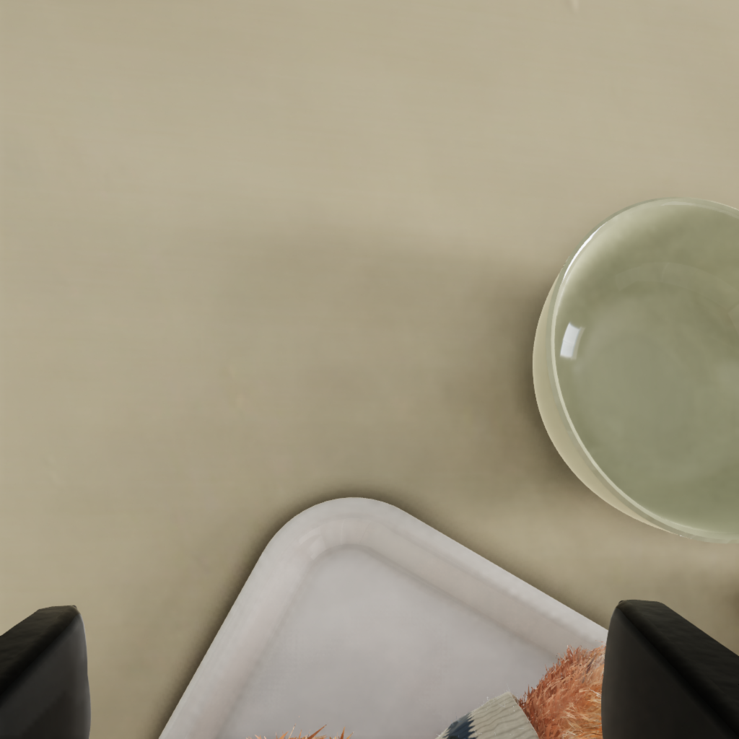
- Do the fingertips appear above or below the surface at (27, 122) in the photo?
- Below
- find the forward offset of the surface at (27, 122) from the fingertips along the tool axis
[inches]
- Approx. 8.8 in
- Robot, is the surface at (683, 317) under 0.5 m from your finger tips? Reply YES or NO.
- YES
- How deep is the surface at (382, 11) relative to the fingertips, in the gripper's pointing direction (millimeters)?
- Approx. 282 mm
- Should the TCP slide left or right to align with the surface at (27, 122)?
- Left
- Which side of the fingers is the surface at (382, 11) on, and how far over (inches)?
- Right 0.6 in
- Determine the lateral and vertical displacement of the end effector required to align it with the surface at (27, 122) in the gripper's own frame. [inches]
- Left 4.6 in, up 3.1 in
